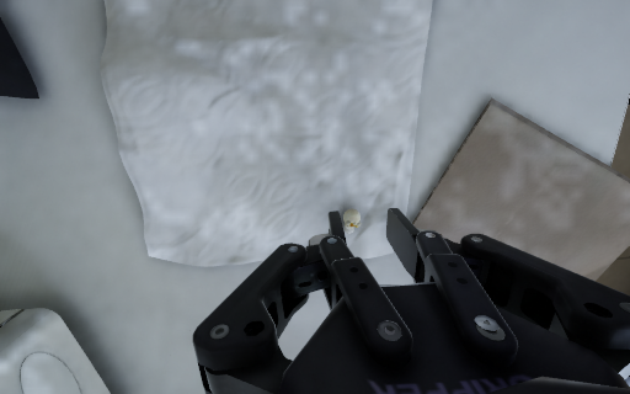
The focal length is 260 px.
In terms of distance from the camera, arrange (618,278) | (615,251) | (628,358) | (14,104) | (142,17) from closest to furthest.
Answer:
(628,358), (142,17), (14,104), (615,251), (618,278)

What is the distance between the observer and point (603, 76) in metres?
0.161

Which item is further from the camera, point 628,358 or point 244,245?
point 244,245

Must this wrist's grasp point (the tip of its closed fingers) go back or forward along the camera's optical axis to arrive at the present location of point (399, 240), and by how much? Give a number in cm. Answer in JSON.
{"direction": "back", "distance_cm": 2.2}

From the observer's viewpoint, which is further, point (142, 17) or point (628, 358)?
point (142, 17)

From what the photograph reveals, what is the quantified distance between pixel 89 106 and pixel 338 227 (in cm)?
17.3

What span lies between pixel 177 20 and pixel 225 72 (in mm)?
34

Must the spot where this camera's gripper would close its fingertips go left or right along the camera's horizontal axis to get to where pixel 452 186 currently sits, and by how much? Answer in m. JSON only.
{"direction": "right", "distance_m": 0.065}

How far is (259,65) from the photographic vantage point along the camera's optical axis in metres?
0.149

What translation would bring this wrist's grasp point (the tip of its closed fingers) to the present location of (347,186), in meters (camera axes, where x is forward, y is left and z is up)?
(0.012, 0.008, 0.024)

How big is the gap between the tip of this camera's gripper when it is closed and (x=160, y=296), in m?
0.174

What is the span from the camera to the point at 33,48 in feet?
0.491

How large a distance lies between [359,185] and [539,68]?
0.430ft

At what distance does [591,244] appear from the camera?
195 millimetres

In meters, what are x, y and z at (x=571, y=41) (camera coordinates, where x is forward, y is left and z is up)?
(0.154, -0.154, 0.094)

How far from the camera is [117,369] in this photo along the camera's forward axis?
0.767 feet

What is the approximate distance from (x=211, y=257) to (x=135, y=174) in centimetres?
7.5

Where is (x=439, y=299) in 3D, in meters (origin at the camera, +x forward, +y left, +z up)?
(0.084, -0.041, -0.034)

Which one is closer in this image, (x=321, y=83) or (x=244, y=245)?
(x=321, y=83)

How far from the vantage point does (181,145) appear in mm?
155

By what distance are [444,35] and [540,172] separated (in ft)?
0.375

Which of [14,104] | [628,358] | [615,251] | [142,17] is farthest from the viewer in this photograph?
[615,251]

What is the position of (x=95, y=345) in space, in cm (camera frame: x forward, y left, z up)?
(22.4, 19.3, -13.0)

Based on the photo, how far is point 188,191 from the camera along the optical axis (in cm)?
16.8

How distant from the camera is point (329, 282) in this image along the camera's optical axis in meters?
0.119

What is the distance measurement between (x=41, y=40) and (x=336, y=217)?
0.201 metres

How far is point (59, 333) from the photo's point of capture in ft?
0.614
